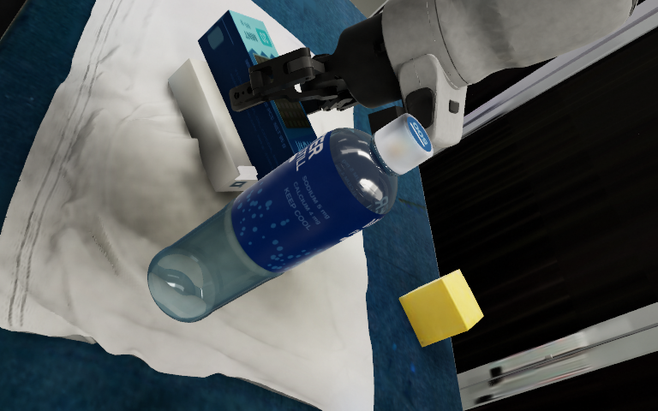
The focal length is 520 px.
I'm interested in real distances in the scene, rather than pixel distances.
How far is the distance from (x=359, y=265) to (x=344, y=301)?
0.072m

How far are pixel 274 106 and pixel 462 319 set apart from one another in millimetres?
356

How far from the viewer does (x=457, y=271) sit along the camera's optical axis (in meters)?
0.712

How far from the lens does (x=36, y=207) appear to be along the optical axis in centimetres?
37.5

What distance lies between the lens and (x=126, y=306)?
39.2 cm

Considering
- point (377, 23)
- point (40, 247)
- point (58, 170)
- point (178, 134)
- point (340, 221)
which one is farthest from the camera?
point (178, 134)

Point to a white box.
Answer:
(208, 124)

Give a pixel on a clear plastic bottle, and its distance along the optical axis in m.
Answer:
(195, 277), 0.371 m

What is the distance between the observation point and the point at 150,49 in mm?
545

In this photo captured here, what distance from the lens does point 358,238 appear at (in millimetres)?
686

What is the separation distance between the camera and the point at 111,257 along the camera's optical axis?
39.8 cm

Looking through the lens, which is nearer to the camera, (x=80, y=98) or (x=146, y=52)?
(x=80, y=98)

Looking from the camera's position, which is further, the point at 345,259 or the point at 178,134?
the point at 345,259

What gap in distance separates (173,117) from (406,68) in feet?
0.797

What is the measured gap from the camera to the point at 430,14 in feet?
1.287

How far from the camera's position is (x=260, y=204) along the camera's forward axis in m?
0.336

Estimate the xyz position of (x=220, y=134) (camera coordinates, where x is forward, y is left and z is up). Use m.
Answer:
(0.503, 0.104, 0.069)

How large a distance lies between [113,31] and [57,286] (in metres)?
0.277

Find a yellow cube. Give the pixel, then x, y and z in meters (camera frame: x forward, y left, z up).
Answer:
(436, 303), at (0.670, -0.137, -0.125)

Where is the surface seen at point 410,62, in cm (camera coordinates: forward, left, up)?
(40.7, -6.3, 11.1)
